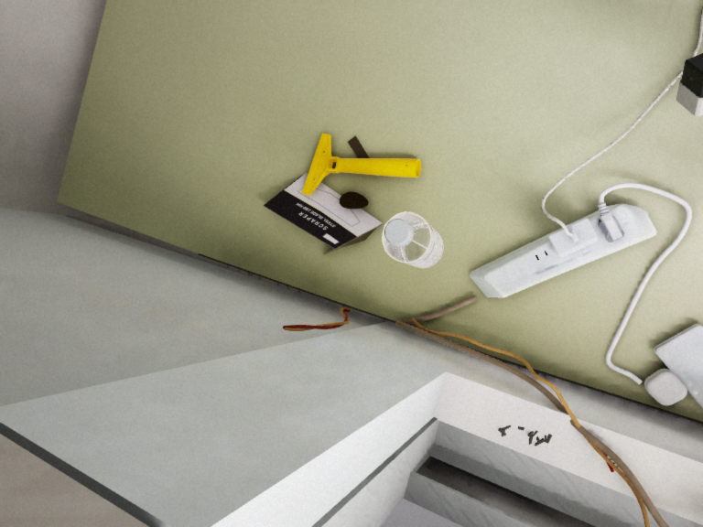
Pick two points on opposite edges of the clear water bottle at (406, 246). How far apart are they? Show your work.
Actual size ≈ 6.4 cm
Edges: (394, 259), (430, 224)
Size in the image = √((430 − 394)² + (259 − 224)²) = 50 px
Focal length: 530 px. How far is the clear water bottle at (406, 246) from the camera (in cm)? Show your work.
Depth = focal length × actual size ÷ size in the image = 530 × 6.4 ÷ 50 = 67.8 cm
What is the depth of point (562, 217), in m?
0.743
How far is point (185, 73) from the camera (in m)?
1.028
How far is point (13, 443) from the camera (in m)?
0.292
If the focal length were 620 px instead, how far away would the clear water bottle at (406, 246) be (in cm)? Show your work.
Depth = focal length × actual size ÷ size in the image = 620 × 6.4 ÷ 50 = 79.4 cm
